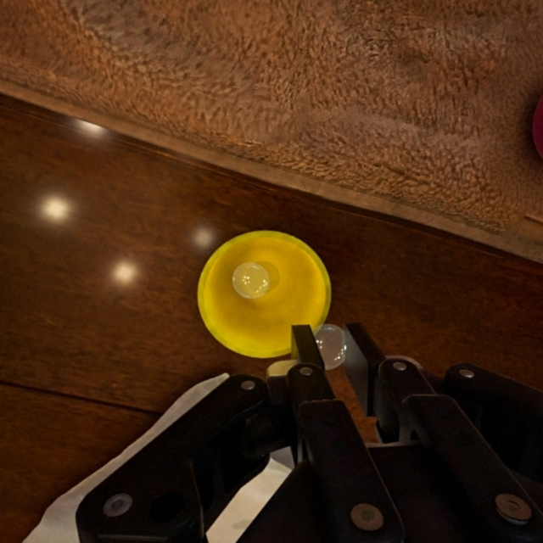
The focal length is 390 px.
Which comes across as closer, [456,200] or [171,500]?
[171,500]

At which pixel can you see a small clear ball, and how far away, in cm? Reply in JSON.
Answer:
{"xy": [258, 282], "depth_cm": 19.9}

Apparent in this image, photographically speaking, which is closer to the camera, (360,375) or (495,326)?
(360,375)

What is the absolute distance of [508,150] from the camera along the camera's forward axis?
0.19 metres

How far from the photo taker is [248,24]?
0.17 meters

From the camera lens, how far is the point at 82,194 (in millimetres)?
194

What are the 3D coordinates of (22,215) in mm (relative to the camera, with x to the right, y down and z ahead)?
(-124, -28, 196)

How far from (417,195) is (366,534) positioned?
0.16 metres

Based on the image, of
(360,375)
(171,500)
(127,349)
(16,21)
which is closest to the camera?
(171,500)

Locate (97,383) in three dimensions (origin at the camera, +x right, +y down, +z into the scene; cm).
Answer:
(-9.8, 6.3, 22.2)

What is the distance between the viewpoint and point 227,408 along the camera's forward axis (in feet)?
0.34

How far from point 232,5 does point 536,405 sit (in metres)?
0.18

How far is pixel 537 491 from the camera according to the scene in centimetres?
7.9

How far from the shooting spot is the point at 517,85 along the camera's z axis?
181 mm

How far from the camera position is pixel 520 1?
0.570 feet

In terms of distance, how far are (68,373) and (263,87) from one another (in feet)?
0.60

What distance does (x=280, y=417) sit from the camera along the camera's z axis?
11.6 cm

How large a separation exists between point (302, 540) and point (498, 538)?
3.2 centimetres
